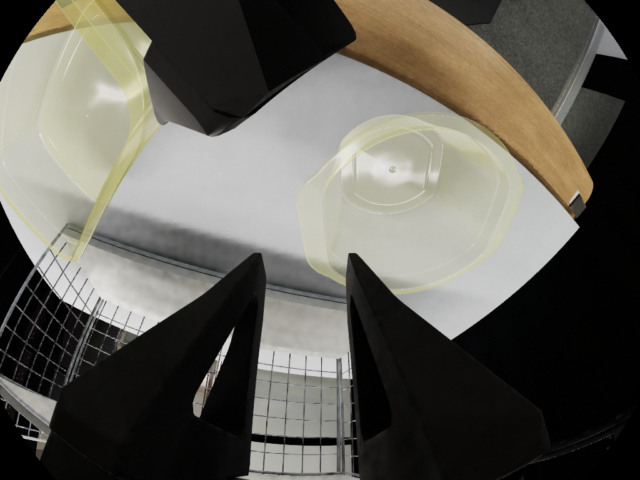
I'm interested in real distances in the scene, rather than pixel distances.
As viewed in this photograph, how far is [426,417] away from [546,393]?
103.8cm

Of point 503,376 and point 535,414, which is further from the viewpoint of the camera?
point 503,376

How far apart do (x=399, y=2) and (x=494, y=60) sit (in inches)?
3.00

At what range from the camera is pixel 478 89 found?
0.402 feet

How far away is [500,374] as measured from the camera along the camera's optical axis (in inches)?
27.87

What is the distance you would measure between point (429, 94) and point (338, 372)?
0.363 meters

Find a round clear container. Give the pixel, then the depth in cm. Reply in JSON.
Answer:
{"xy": [429, 247], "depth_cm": 14.6}

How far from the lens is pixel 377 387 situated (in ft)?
0.214

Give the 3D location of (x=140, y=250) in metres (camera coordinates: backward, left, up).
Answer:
(-0.199, 0.177, -0.010)

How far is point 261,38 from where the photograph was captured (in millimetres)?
22

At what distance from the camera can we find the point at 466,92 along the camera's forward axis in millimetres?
126

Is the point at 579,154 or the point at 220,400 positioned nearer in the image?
the point at 220,400

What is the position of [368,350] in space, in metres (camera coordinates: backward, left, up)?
(-0.072, -0.015, -0.035)

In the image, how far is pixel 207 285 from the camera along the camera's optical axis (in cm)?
20.8

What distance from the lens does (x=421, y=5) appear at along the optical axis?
0.090 metres

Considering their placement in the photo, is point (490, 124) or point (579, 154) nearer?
point (490, 124)

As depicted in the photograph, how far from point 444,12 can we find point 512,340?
1.066 m

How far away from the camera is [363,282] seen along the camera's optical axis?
6.3 centimetres
